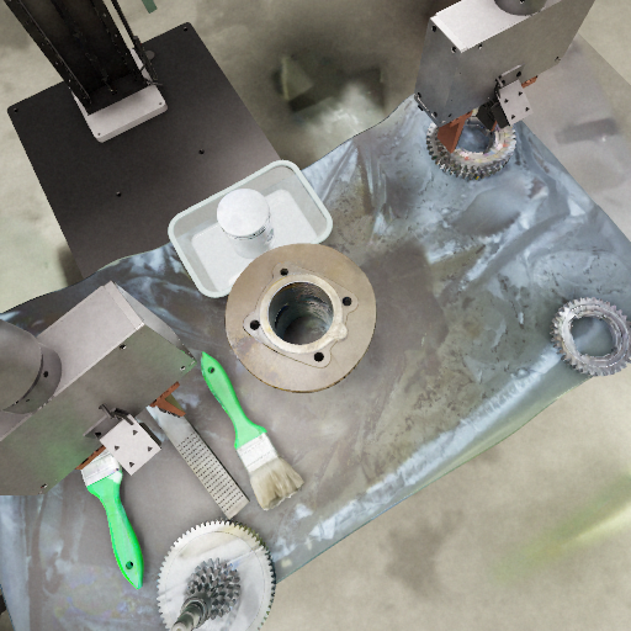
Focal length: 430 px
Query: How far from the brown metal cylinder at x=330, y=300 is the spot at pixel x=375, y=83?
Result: 1.311 m.
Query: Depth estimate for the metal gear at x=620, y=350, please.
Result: 0.453 m.
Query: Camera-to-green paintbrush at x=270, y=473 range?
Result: 0.433 m.
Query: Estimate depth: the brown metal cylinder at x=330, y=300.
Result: 0.373 m.
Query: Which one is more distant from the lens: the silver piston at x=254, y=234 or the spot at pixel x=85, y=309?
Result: The silver piston at x=254, y=234.
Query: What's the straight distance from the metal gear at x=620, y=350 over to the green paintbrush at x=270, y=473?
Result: 0.388 m.
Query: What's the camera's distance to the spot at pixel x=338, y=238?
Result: 0.512 m.
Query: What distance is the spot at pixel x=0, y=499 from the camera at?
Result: 0.447 m.
